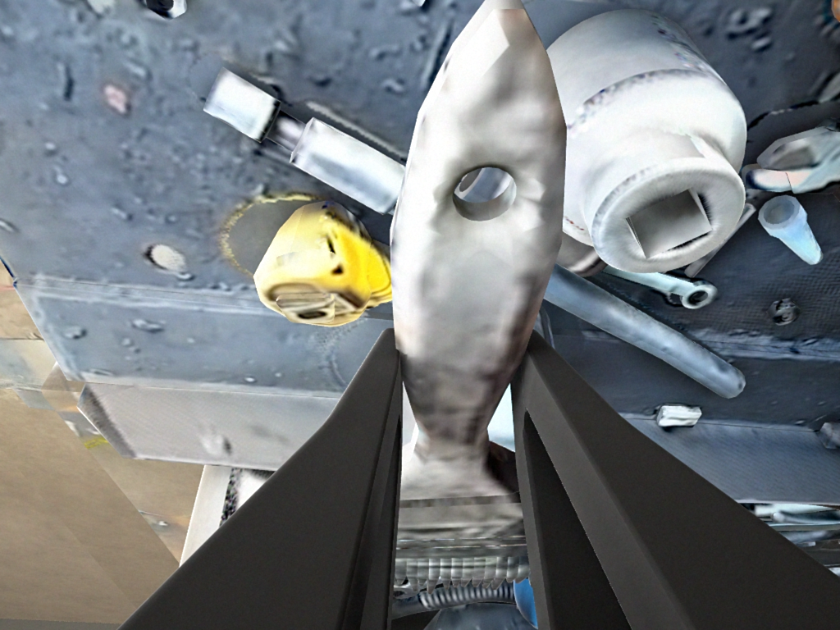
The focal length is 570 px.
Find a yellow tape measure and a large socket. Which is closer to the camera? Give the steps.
Yellow tape measure: pixel (328, 281), depth ≈ 23.5 cm
Large socket: pixel (623, 145), depth ≈ 16.3 cm
Comparison: 16.3 < 23.5
Closer: large socket
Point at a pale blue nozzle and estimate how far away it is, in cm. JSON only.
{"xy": [779, 216], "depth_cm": 24.6}
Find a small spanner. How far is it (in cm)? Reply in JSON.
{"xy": [692, 288], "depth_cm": 28.2}
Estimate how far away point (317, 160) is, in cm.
21.6
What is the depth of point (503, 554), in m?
0.150
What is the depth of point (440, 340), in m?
0.087
